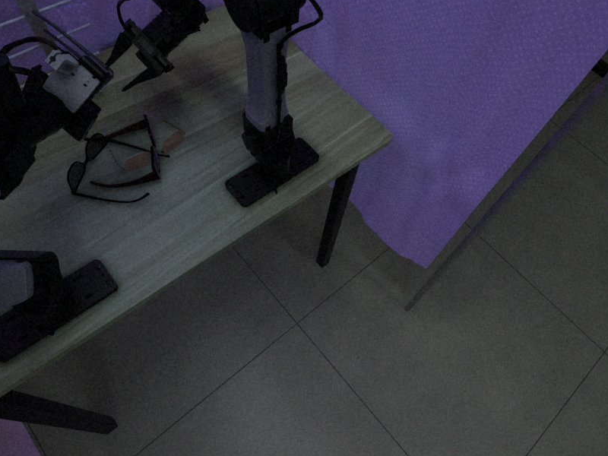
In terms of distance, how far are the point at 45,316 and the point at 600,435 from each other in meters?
1.657

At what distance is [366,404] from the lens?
4.599 feet

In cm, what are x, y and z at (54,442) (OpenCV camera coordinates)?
(-72.4, 62.4, 130.0)

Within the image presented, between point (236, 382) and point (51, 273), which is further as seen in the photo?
point (236, 382)

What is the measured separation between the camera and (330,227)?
1344 millimetres

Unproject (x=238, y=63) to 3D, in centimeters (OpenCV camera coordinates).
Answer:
(-15.6, -39.3, 104.4)

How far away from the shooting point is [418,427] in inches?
54.31

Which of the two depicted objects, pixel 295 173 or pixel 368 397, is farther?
pixel 368 397

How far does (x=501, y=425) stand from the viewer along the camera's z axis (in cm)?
139.8

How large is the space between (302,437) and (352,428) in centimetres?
15.8

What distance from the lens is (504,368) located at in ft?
4.871

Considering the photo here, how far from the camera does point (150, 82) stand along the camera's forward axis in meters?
0.995

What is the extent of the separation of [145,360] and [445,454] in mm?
1000

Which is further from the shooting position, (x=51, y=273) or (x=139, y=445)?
(x=139, y=445)

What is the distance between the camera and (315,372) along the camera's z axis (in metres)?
1.439

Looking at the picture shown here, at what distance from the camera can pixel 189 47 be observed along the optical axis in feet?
3.466

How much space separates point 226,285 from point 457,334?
84.5cm
